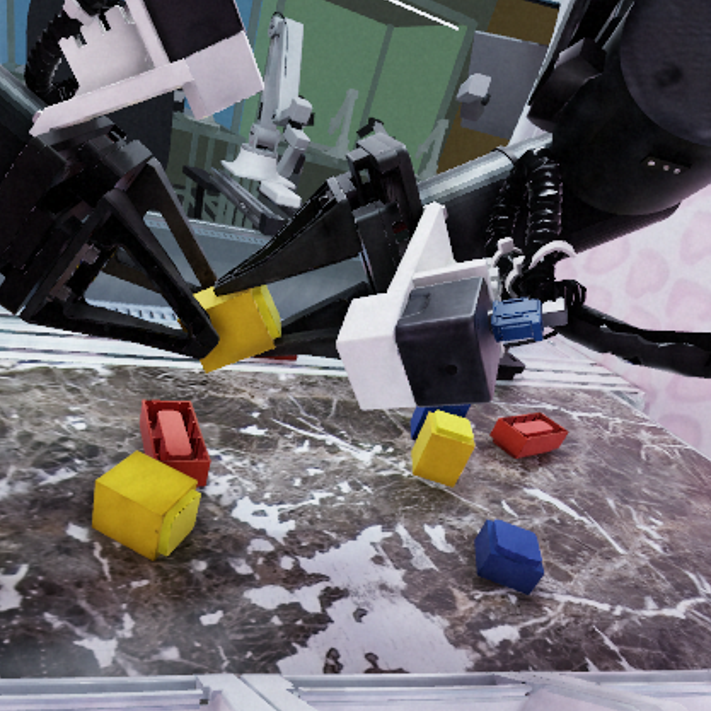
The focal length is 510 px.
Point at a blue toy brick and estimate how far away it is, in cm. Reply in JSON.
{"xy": [498, 556], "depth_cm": 29.5}
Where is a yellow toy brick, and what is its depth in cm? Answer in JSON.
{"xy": [144, 507], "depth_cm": 24.1}
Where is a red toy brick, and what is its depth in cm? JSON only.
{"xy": [544, 432], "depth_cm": 45.4}
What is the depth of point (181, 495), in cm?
25.3
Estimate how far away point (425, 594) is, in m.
0.281
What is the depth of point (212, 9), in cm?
18.5
